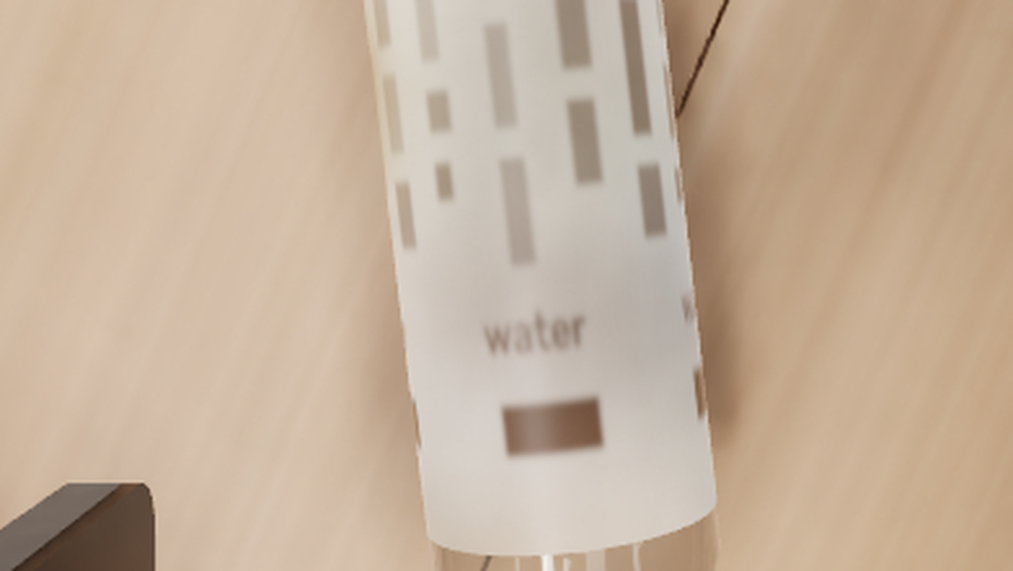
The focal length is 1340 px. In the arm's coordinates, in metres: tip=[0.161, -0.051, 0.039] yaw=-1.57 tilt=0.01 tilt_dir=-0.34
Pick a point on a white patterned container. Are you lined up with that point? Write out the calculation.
White patterned container: pixel (559, 427)
Spot straight below the gripper: (580, 432)
Offset right in the picture ≈ -0.003 m
Offset up in the picture ≈ 0.000 m
Picture right, in the arm's axes = (cos(yaw), sin(yaw)) = (cos(-1.57), sin(-1.57)) = (0.001, -1.000)
Picture up, in the arm's axes = (-sin(yaw), cos(yaw)) = (1.000, 0.001)
Move = offset right * picture right + offset up * picture up = -0.003 * (0.001, -1.000) + 0.000 * (1.000, 0.001) = (0.000, 0.003) m
Target = tip + move = (0.161, -0.051) + (0.000, 0.003) = (0.161, -0.048) m
Distance to move = sqrt(0.000^2 + 0.003^2) = 0.003 m
Lined up (within 0.02 m)? 0.003 < 0.02, so yes
